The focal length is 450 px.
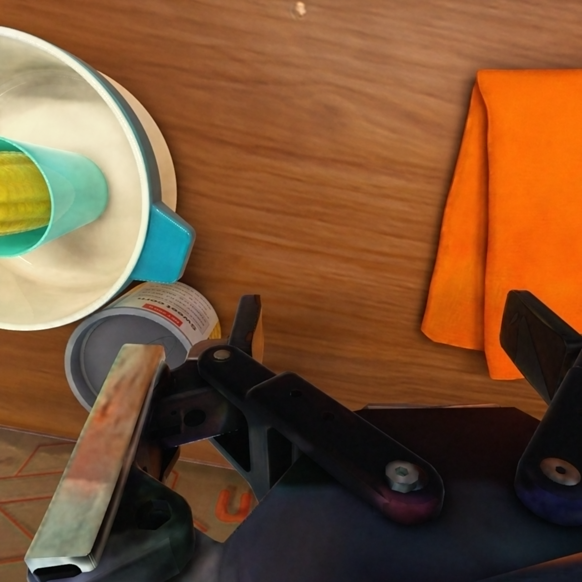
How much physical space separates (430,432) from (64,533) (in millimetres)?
67

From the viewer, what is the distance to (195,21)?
0.726 feet

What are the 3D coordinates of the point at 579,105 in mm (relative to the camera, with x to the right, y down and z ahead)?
(136, -88, 212)

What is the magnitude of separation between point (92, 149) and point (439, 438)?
225mm

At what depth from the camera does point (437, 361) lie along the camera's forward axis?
26.6cm

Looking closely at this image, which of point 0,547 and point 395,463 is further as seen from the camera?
point 0,547

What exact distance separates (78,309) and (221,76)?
0.135 meters

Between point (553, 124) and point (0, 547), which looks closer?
point (553, 124)

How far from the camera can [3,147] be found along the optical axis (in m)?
0.195

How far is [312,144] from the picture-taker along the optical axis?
23.5 centimetres

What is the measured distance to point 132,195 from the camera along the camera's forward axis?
242 millimetres

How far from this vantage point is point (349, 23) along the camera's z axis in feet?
0.719

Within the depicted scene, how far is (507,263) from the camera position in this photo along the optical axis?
22.9 centimetres

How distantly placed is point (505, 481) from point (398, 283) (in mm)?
181

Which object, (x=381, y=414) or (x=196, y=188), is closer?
(x=381, y=414)

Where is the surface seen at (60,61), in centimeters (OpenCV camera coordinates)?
(-10.7, -10.7, 20.9)

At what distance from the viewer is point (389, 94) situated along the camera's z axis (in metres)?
0.227
